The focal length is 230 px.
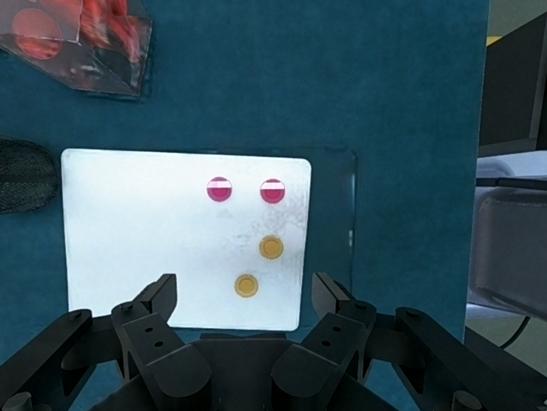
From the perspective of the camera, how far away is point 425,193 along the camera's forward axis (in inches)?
12.27

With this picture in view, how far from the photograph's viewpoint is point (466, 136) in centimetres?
31.2

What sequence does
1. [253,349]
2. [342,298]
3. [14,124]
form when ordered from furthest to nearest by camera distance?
[14,124], [342,298], [253,349]

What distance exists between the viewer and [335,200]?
29.7 cm

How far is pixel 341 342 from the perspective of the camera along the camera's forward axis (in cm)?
7.0

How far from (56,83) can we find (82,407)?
16.62 inches

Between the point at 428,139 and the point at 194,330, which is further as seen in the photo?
the point at 428,139

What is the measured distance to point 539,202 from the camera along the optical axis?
1.352 ft

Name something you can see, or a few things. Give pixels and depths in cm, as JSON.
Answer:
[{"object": "whiteboard", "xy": [133, 207], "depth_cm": 25.9}, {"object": "clear box", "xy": [78, 12], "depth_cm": 15.4}, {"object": "black mesh pen cup", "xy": [30, 178], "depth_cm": 20.5}]

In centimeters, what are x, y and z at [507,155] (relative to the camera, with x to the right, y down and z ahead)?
(62.2, -12.9, 72.4)

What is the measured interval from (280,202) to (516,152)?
443mm

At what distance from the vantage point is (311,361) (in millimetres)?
58

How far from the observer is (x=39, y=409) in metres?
0.051

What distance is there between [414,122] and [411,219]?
0.117 m

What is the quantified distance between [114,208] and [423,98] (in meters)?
0.392

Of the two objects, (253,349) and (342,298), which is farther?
(342,298)

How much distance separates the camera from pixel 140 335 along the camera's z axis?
0.066 m

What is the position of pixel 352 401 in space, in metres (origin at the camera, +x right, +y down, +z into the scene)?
(0.019, 0.049, 0.058)
